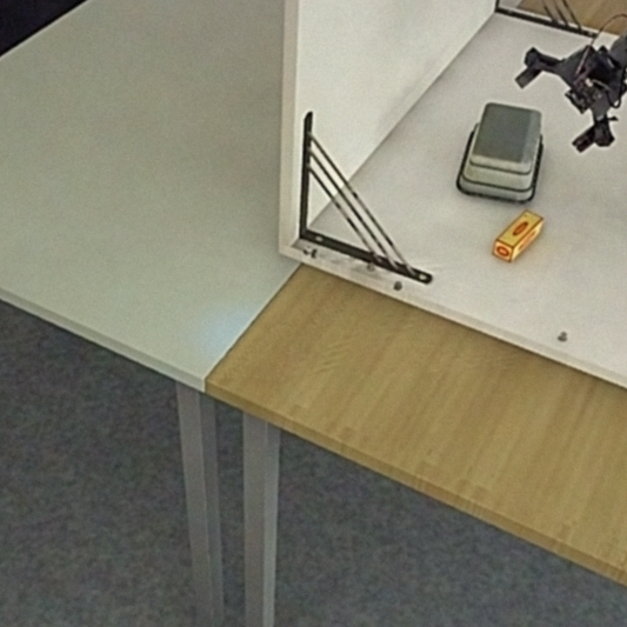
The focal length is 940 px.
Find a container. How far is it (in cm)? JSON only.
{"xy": [499, 158], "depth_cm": 130.4}
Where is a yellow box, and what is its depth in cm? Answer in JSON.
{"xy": [522, 237], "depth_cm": 124.3}
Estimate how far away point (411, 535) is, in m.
1.834
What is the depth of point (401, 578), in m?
1.770
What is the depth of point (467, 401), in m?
1.103
